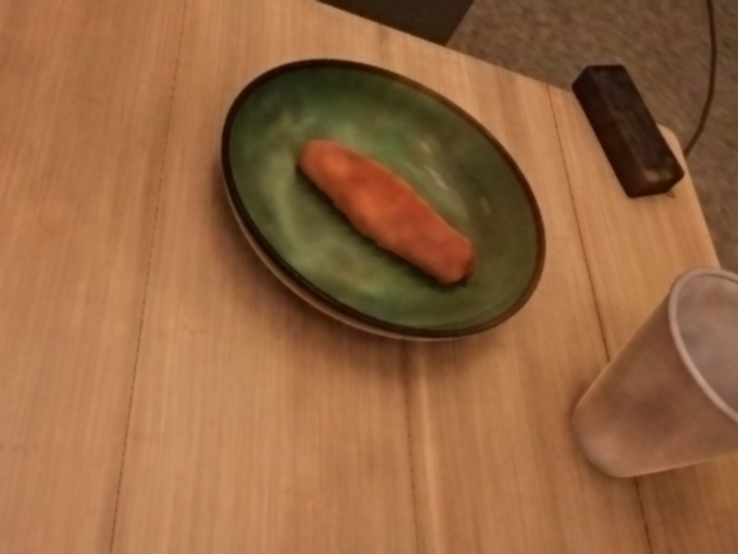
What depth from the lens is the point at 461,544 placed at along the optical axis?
438 mm

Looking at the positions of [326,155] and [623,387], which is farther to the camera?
[326,155]

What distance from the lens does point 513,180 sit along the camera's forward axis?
550 mm

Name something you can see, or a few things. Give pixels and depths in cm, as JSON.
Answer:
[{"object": "dark oblong block", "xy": [619, 131], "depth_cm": 67.7}]

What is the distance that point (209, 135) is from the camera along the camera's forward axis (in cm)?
51.9

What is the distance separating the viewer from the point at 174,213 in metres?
0.475

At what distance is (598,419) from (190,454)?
237 millimetres

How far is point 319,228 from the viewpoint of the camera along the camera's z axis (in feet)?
1.650

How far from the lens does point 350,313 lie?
426 millimetres

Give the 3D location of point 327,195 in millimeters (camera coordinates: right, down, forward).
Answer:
(-26, -51, 520)

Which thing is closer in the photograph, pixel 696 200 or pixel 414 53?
pixel 414 53

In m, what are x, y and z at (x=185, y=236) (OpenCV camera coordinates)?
(-0.105, -0.023, 0.470)

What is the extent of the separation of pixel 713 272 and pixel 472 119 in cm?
18.8

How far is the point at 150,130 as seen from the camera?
50.1cm

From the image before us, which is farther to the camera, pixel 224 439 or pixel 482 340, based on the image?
pixel 482 340

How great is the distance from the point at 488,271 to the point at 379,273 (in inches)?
2.93

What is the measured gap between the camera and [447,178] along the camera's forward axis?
1.852 feet

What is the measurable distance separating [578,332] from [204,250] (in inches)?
10.23
